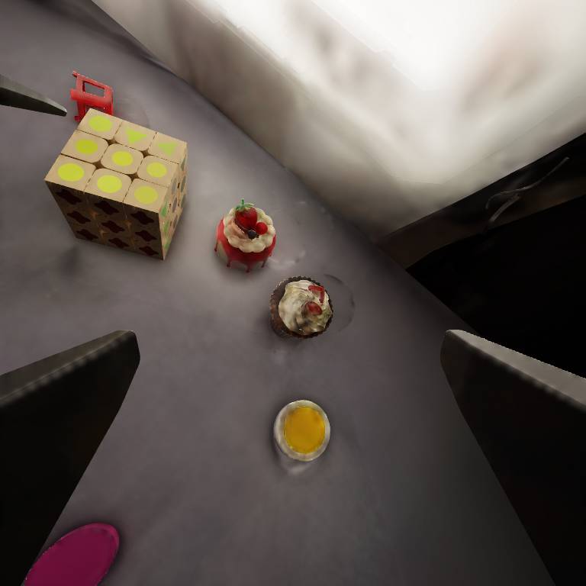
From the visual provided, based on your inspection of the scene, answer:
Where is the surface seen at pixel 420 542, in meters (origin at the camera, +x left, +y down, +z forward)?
(-0.127, 0.250, 0.322)

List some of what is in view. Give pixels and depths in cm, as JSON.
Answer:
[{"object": "red toy stool", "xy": [94, 100], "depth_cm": 36.4}, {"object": "puzzle cube", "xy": [129, 189], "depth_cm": 27.3}, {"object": "cupcake", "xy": [312, 317], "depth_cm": 30.8}]

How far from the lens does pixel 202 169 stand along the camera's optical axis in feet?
1.351

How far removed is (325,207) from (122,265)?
26.8 centimetres

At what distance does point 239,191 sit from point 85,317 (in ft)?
0.752

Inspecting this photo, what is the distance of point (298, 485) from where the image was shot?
308 millimetres

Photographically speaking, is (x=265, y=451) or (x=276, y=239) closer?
(x=265, y=451)

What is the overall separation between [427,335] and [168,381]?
319 mm

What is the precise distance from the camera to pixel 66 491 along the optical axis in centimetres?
6.6

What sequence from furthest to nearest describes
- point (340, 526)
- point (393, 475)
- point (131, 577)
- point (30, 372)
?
point (393, 475)
point (340, 526)
point (131, 577)
point (30, 372)

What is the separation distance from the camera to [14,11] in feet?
1.357

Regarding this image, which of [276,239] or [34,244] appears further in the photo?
[276,239]

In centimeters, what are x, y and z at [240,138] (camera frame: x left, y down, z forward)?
(7.3, -21.7, 45.1)

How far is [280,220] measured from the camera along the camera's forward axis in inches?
16.48

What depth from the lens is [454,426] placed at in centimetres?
38.4

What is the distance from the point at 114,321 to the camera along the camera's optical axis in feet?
1.025

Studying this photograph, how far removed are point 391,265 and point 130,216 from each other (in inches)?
12.88

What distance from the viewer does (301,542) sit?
0.954 ft
